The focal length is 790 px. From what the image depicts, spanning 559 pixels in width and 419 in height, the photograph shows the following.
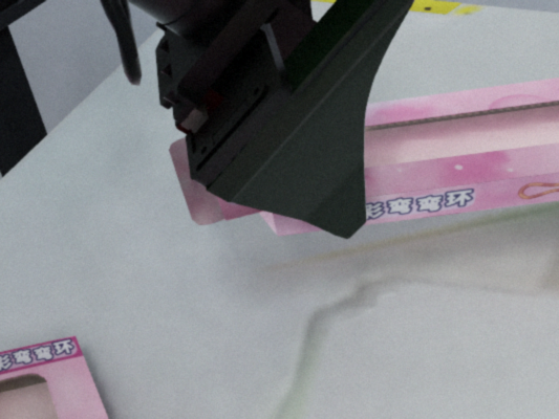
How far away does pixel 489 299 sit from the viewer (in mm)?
393

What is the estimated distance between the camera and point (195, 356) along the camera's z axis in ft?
1.26

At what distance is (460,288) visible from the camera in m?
0.40

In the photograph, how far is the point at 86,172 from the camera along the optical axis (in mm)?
510

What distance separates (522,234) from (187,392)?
19.6 cm

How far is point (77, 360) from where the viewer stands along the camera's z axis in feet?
1.20

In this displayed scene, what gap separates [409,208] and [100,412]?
0.16m

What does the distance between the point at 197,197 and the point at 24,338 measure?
0.425ft

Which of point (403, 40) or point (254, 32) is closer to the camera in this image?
point (254, 32)

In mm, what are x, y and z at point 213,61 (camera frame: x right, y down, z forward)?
(-24, -54, 286)

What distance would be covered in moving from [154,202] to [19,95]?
1.160 ft

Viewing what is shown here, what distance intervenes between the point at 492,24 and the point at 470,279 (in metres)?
0.27

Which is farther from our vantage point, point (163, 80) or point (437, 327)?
point (437, 327)

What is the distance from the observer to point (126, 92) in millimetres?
579

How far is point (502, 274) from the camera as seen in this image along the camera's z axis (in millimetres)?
404

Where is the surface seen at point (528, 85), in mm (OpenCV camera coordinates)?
(123, -62, 395)

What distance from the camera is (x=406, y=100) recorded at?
0.39 m

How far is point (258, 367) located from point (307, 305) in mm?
45

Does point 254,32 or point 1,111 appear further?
point 1,111

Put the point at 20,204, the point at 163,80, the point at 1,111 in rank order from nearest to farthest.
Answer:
the point at 163,80
the point at 20,204
the point at 1,111

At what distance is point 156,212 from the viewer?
472 millimetres

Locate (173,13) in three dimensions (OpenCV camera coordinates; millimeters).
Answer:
(-38, -71, 286)

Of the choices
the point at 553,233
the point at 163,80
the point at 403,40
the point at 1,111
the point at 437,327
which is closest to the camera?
the point at 163,80
